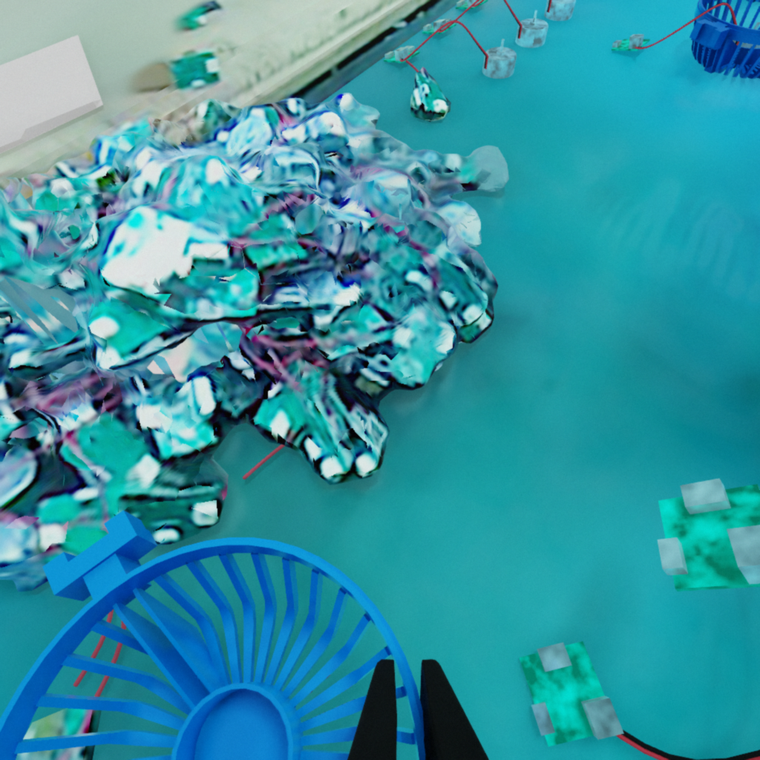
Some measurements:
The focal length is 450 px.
Give me the side offset to the electronic component @ (717,515), measured from the fingertips.
Maybe 6.9 centimeters right.

From the tips of the fingers, how far forward along the approach axis is the electronic component @ (717,515)?
About 1.6 centimeters along the axis.

